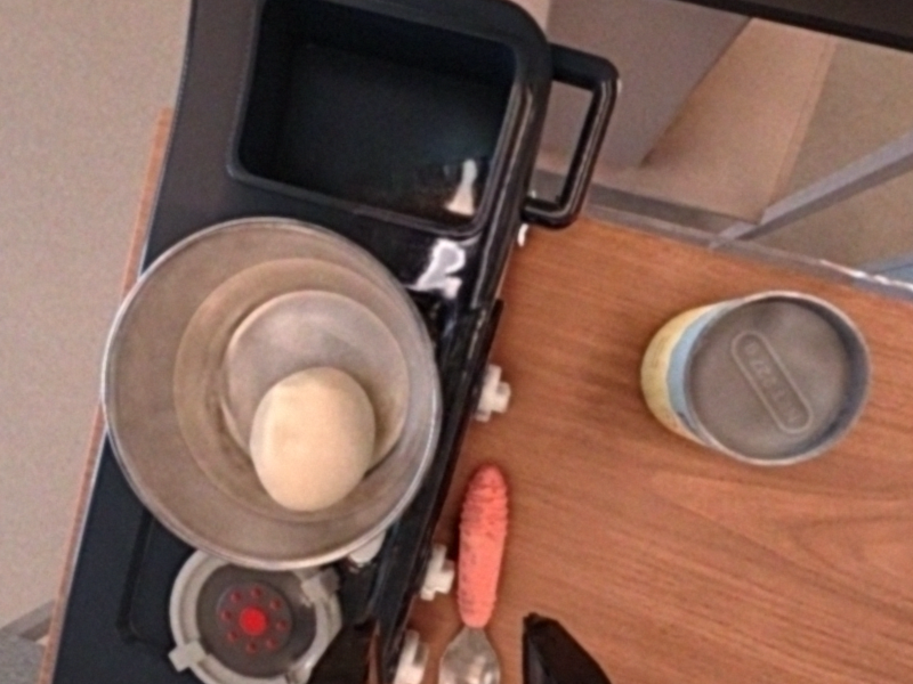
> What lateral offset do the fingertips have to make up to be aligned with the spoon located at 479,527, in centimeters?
right 1.7 centimeters
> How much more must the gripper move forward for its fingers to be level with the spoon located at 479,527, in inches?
3.0 inches
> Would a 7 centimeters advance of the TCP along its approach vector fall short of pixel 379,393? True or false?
false
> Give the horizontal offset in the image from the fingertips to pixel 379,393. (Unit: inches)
left 1.1 inches
